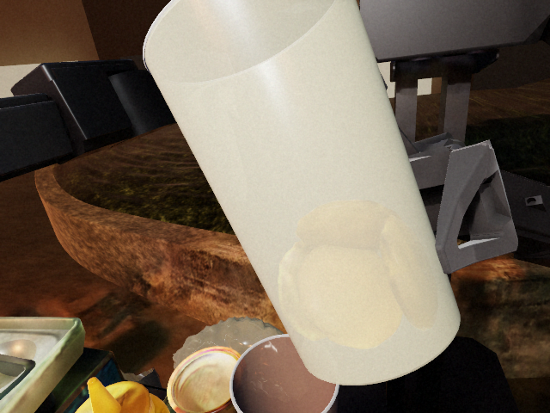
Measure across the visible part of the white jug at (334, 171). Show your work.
Actual size: about 8.6 cm
Opposite edges: (222, 209), (405, 148)
Size in pixels = sqrt((405 - 222)^2 + (209 - 148)^2) = 193 px
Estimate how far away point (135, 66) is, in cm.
47.6
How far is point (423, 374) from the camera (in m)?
0.921
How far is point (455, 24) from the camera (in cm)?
48.4
